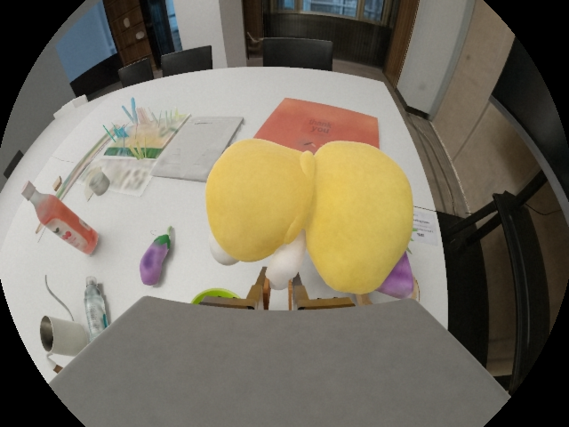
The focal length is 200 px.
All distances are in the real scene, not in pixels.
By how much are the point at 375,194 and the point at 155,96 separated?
3.433ft

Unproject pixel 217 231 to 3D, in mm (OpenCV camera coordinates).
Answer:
(-46, 12, 132)

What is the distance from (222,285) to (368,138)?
1.514 ft

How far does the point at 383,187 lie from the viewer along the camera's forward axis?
0.133 meters

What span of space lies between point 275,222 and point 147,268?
11.10 inches

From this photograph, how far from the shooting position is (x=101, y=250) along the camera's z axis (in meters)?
0.307

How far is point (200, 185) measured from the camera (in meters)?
0.393

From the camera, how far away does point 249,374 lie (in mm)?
41

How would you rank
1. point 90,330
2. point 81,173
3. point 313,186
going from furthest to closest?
1. point 81,173
2. point 90,330
3. point 313,186

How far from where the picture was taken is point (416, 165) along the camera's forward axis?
0.432 metres

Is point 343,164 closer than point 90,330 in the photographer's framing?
Yes

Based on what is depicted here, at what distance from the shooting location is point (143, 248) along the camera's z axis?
31.5 centimetres

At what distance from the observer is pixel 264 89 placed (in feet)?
2.100

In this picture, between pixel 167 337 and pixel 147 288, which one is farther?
pixel 147 288

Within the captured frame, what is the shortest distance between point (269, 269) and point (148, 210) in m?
0.364

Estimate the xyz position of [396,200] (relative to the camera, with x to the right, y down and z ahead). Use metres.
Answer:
(0.078, -0.009, 0.125)

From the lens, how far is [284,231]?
119mm

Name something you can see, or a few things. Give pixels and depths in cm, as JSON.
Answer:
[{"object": "clear small bottle", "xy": [92, 313], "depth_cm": 20.3}, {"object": "grey booklet", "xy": [188, 154], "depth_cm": 43.6}, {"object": "yellow plush toy", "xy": [260, 177], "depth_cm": 10.9}, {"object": "red-pink bottle", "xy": [81, 241], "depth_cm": 26.5}, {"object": "purple toy eggplant", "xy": [149, 262], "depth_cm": 27.3}]
